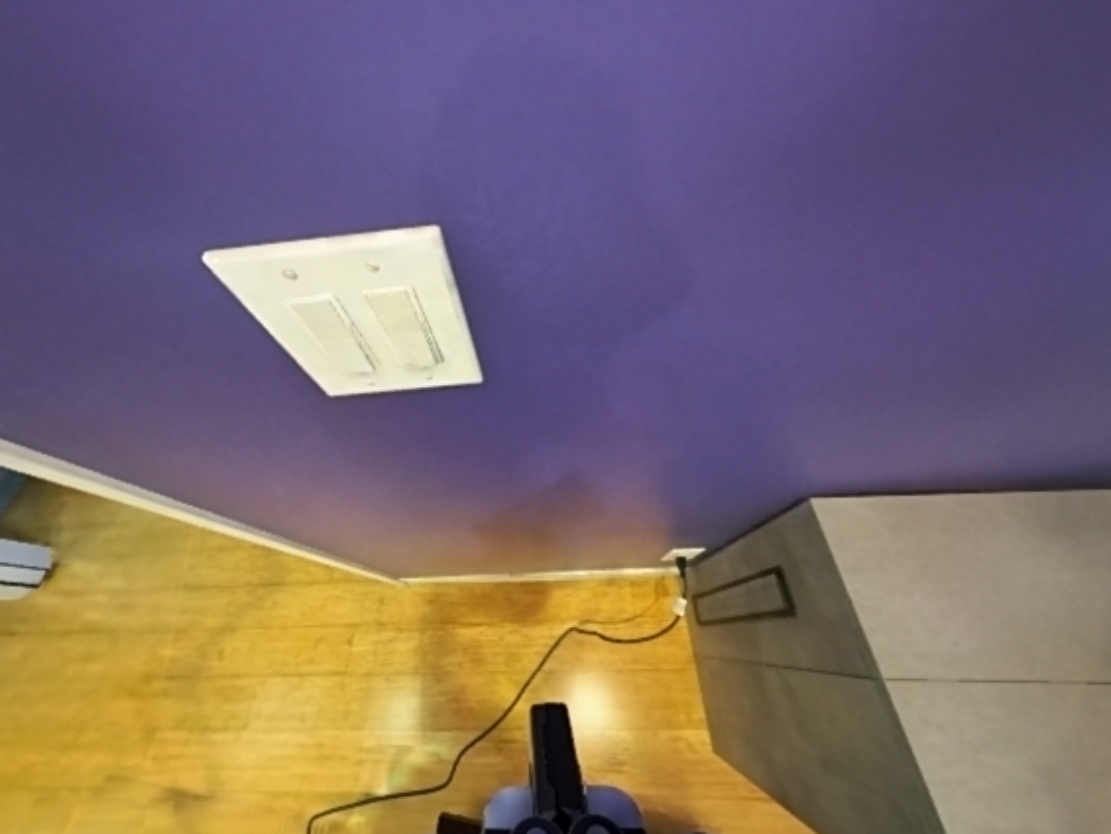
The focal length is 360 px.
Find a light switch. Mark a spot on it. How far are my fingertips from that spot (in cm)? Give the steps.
Where the fingertips would meet: at (548, 732), depth ≈ 11.5 cm
Light switch: at (345, 358), depth ≈ 25.3 cm
Ahead = object depth - fingertip depth = 25.3 - 11.5 = 13.8 cm
Right of the fingertips ≈ -12.9 cm
Down from the fingertips ≈ -14.4 cm
Distance = sqrt(ahead^2 + right^2 + down^2) = sqrt(13.8^2 + (-12.9)^2 + (-14.4)^2) = 23.8 cm
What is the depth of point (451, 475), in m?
0.459
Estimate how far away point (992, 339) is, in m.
0.266
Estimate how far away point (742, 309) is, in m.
0.236
